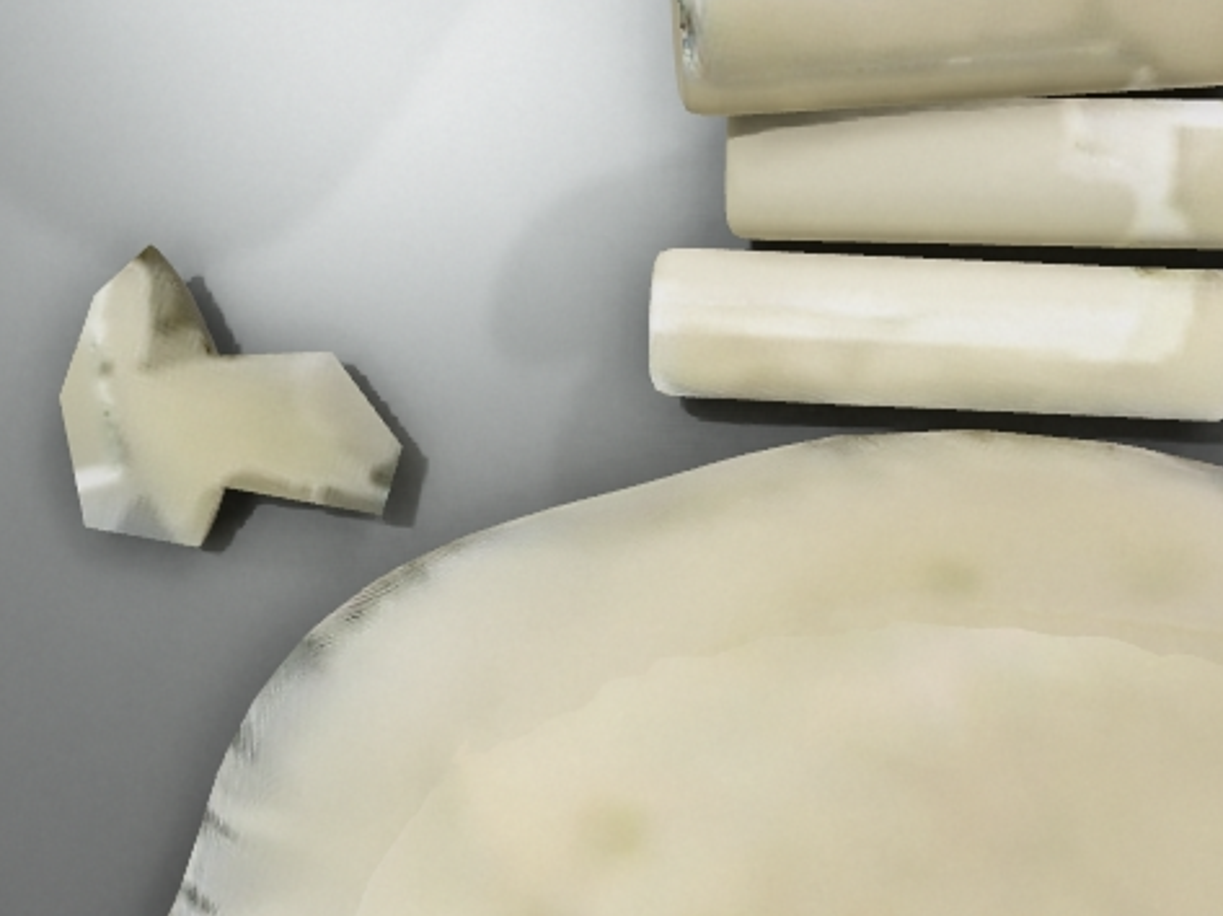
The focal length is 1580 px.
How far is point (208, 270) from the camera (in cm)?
23.1
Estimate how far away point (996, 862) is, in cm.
20.1
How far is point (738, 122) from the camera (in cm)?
21.1
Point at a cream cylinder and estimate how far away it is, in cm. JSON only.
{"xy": [937, 14], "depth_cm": 19.9}
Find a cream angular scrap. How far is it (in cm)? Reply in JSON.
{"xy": [210, 425], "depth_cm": 22.3}
